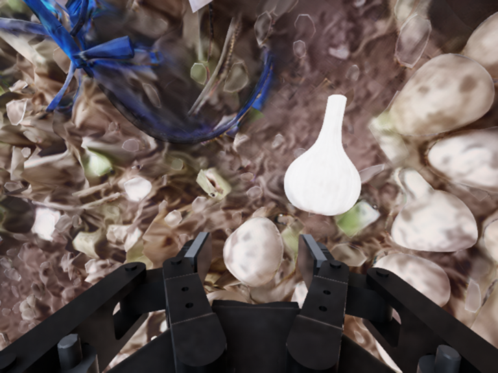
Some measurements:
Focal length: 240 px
TCP approach offset of pixel [242, 221] (cm) ... 3.4
pixel [67, 246] depth value (cm) ... 19.2
gripper translation to pixel [15, 303] (cm) ... 21.3 to the left, then 7.4 down, then 4.1 forward
end effector lateral offset to pixel [67, 246] (cm) ... 15.2 to the left
horizontal and vertical gripper correction for pixel [242, 221] (cm) ... 0.9 to the left, then 0.7 up
